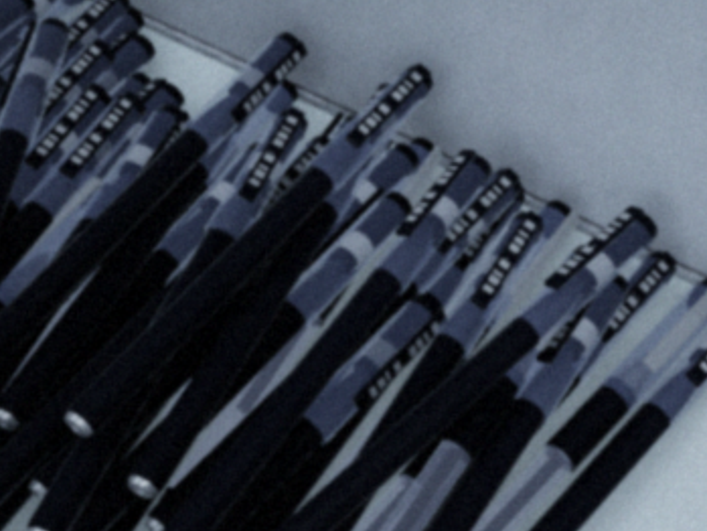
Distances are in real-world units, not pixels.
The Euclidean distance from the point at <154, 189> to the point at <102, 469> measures 4 in.
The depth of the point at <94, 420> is 12 in.
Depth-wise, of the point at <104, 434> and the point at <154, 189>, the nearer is the point at <104, 434>.
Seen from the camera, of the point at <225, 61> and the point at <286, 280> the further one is the point at <225, 61>.
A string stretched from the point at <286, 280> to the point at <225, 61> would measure 5 in.
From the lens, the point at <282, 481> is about 12 in away.
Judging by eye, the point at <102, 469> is 12 in from the camera.
